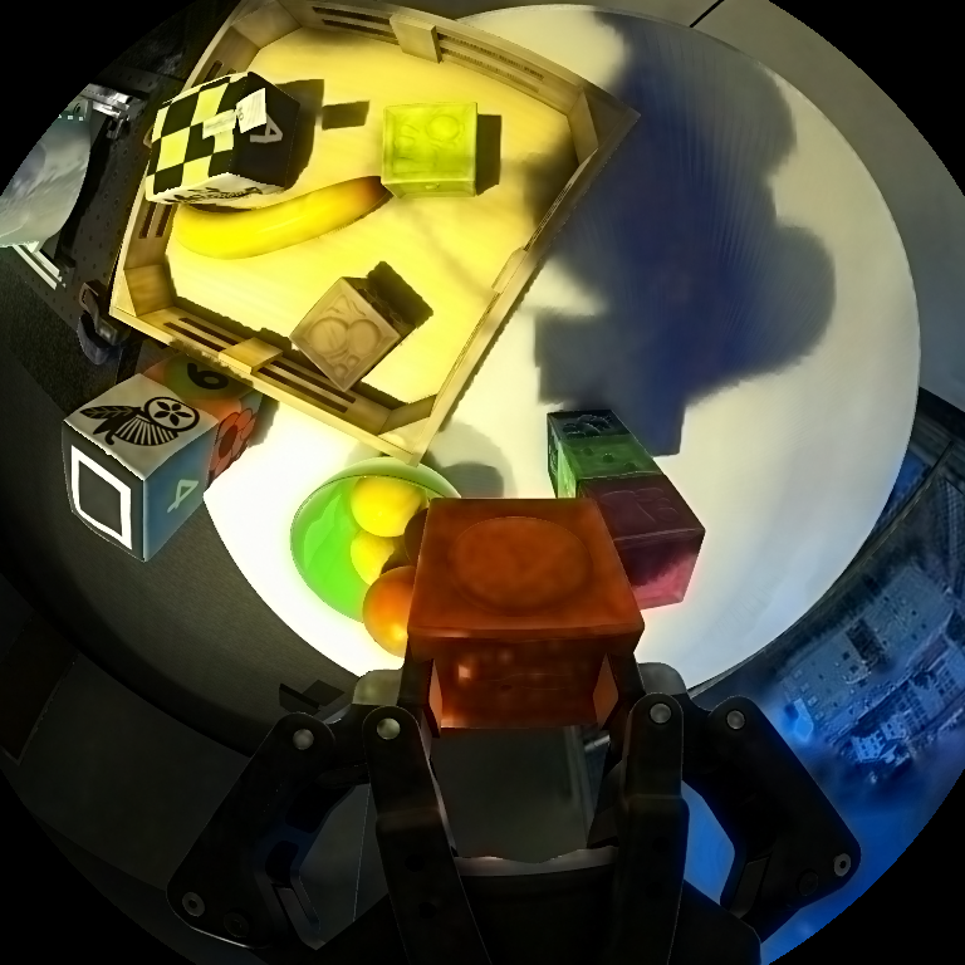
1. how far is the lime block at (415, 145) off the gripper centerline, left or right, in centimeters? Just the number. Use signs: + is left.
4.8
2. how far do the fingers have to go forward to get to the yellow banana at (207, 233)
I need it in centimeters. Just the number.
16.2
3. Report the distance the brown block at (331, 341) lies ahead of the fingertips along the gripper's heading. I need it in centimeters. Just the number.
15.2
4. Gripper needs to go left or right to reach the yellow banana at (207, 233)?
left
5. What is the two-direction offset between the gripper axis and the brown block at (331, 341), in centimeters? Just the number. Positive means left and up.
10.4, 5.6
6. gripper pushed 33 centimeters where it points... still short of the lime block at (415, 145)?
nope
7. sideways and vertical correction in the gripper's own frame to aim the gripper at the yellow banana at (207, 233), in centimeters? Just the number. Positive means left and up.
19.8, 14.7
